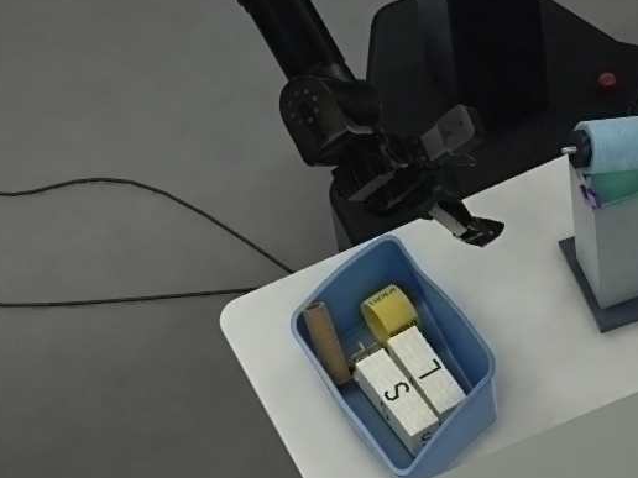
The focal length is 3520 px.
From where the picture was taken, the apron roll located at [607, 141] is about 4.47 metres away.
The depth of the dispenser box located at [634, 253] is 4.67 metres.
Judging by eye, the point at [225, 329] is 4.81 metres from the camera.
